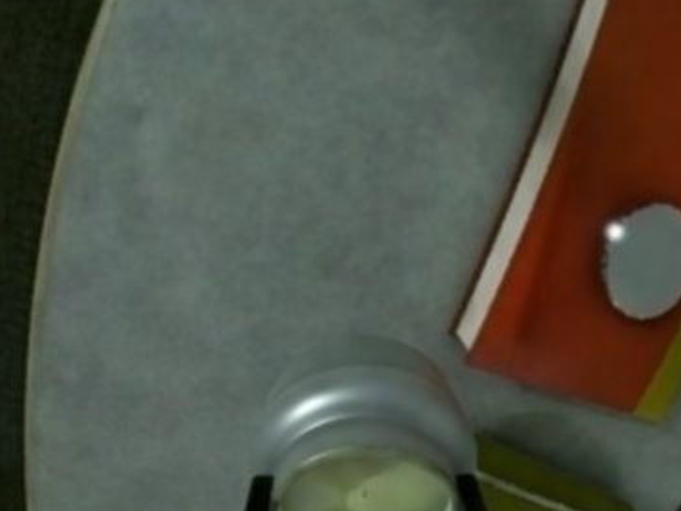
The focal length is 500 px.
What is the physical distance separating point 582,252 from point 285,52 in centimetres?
18.7

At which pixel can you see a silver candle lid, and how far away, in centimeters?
(660, 235), 21.9 centimeters

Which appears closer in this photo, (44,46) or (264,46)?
(264,46)

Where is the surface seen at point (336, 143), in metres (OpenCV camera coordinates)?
(-0.002, -0.060, 0.265)

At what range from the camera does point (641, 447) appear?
31.7cm

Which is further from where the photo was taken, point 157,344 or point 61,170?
point 157,344

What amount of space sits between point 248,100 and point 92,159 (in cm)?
9.9

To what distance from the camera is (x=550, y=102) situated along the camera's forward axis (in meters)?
0.25

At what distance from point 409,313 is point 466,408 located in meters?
0.08

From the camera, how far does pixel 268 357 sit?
29.6 centimetres

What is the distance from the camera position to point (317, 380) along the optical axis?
0.15m

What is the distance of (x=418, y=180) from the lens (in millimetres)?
270

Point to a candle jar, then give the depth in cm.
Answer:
(371, 416), 13.9 cm

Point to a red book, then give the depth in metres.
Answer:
(638, 117), 0.217 metres

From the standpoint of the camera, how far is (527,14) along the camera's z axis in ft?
0.81

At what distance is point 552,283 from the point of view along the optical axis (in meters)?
0.24

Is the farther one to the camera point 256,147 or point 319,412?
point 256,147

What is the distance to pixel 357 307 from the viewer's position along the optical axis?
0.29m

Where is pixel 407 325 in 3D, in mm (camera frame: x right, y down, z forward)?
(40, 41, 291)

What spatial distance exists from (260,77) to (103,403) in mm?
234
